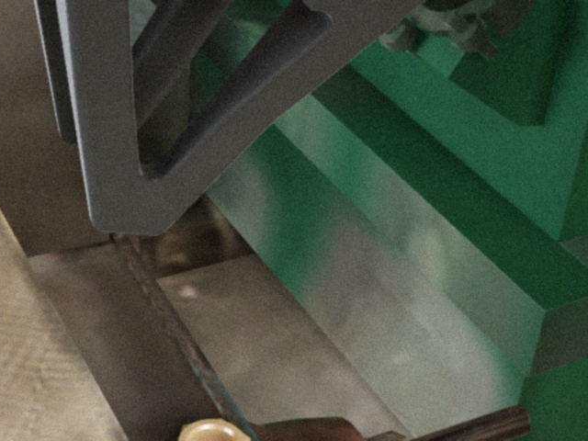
What's the camera's distance to the spot at pixel x=401, y=168?
Options: 1.154 meters | 0.648 meters | 2.055 meters
1.154 meters

What is the distance between the spot at pixel x=409, y=73 and the spot at pixel x=457, y=354, measured point to point?
Options: 0.282 meters | 0.548 meters
0.282 meters

Who is nearer to the camera, the spot at pixel x=497, y=412 or the spot at pixel x=409, y=73?
Options: the spot at pixel x=409, y=73 | the spot at pixel x=497, y=412
the spot at pixel x=497, y=412

How far off is the spot at pixel x=417, y=57 from whoever took this picture?
Options: 2.047 meters | 1.019 meters
1.019 meters

How far back from the lens is the spot at pixel x=256, y=83?
Options: 0.137 meters | 0.229 meters
0.229 meters

Not the pixel distance, the real one: how far is the spot at pixel x=256, y=83 from the spot at pixel x=100, y=33?
Options: 0.033 meters | 0.110 meters | 0.060 meters
0.033 meters

